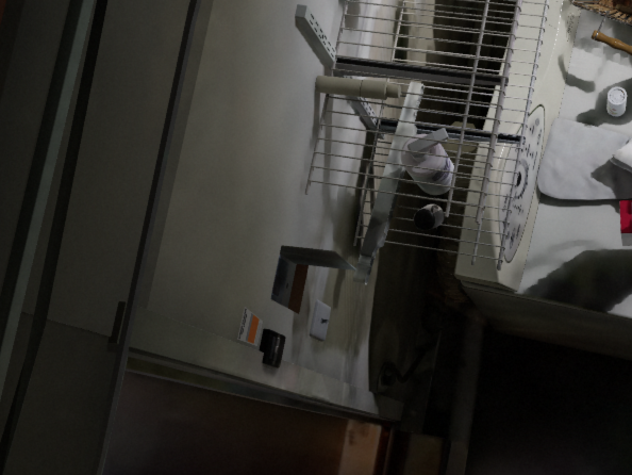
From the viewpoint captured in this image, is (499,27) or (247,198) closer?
(247,198)

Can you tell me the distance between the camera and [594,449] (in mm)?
3447

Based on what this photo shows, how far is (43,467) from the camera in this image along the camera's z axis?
1.316 m

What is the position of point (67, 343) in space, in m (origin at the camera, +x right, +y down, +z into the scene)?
(-0.271, 0.115, 1.328)

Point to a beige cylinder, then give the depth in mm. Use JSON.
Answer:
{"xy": [350, 88], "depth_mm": 2079}

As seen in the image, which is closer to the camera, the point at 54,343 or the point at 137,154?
the point at 54,343

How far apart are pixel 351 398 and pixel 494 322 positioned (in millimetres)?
709

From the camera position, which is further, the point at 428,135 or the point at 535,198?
the point at 535,198

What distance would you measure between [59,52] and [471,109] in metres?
2.514

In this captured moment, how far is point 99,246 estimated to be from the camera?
136.3 centimetres

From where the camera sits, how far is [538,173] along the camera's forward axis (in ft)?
8.794

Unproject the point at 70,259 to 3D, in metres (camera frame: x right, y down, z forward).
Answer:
(-0.262, 0.023, 1.299)

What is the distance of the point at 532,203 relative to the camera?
2.682 m

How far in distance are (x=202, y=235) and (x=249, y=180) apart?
18.8cm

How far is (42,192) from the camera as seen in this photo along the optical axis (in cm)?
118.6

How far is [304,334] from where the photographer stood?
2285mm

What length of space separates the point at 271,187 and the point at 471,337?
1.724m

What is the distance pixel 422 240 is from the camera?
11.039 ft
